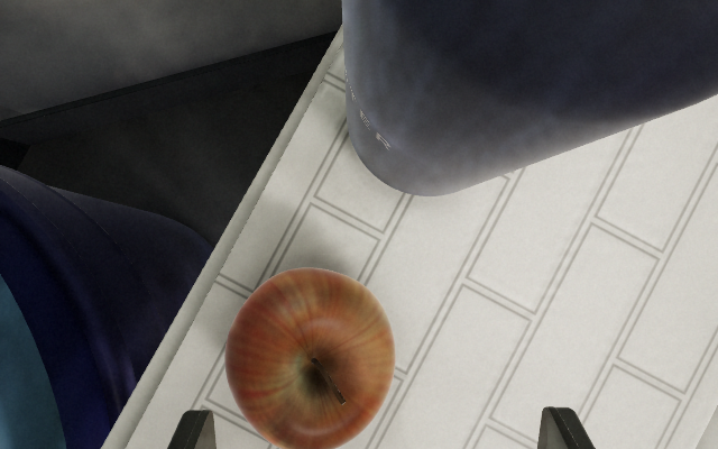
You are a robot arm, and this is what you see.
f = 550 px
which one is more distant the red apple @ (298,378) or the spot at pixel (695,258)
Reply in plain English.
It's the spot at pixel (695,258).
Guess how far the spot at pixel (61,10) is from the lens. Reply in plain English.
It's about 704 millimeters away.
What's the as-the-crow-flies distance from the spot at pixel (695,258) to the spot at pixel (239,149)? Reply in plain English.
973 millimeters or so.
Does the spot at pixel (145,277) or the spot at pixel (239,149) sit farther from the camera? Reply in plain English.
That would be the spot at pixel (239,149).
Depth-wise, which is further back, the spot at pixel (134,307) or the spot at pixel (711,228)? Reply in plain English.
It would be the spot at pixel (134,307).
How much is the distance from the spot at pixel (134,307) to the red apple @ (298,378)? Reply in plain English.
I get 373 millimeters.
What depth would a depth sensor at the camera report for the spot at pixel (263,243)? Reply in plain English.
Somewhere near 240 millimeters.
